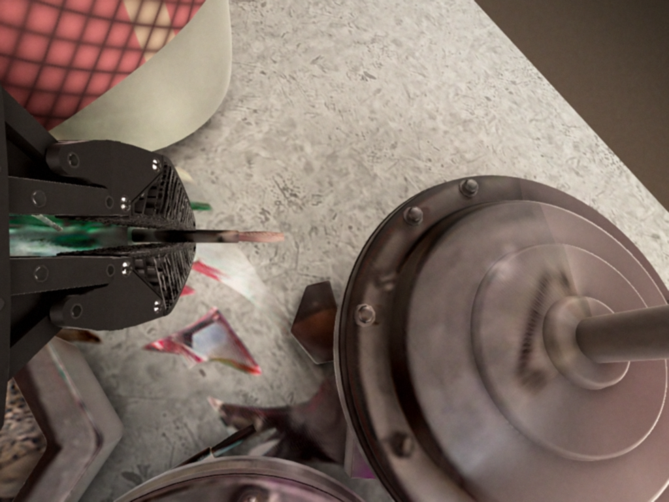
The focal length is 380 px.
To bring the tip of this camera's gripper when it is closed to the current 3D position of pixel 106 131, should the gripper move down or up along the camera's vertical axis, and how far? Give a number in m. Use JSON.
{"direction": "up", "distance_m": 0.058}

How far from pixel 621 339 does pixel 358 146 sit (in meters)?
0.207

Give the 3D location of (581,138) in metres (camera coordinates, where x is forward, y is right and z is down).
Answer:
(0.332, 0.217, -0.099)

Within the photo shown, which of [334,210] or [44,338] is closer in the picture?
[44,338]

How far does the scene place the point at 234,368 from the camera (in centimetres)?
22.3

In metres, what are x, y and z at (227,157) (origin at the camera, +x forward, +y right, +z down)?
(0.265, -0.075, -0.066)

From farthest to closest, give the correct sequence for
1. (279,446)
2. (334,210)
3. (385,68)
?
(385,68), (334,210), (279,446)

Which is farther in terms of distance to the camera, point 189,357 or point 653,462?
point 189,357

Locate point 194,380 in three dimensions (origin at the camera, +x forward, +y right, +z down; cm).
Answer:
(21.7, -8.1, 7.4)

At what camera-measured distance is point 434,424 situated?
0.155m

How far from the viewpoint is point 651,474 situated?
6.40 inches

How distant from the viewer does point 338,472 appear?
0.708ft

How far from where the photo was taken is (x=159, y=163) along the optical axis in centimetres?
14.1

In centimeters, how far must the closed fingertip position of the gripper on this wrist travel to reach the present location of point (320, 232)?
9.3

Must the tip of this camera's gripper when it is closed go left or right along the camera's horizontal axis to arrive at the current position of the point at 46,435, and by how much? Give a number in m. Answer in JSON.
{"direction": "left", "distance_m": 0.047}

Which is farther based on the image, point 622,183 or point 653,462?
point 622,183

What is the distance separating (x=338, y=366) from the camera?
179 mm

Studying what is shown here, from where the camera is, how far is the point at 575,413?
6.00 inches

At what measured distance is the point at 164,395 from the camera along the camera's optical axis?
21.2cm

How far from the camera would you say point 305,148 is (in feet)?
0.914

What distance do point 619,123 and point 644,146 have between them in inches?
5.23

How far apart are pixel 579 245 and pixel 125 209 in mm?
202

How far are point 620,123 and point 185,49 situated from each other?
1.861 metres

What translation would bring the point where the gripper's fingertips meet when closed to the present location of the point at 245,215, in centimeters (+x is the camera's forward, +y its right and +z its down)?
(5.8, 1.7, -1.6)

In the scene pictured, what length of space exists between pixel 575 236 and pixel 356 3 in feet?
0.903

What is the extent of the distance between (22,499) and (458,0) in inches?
18.36

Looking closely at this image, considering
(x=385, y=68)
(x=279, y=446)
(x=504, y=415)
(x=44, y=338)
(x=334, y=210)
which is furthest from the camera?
(x=385, y=68)
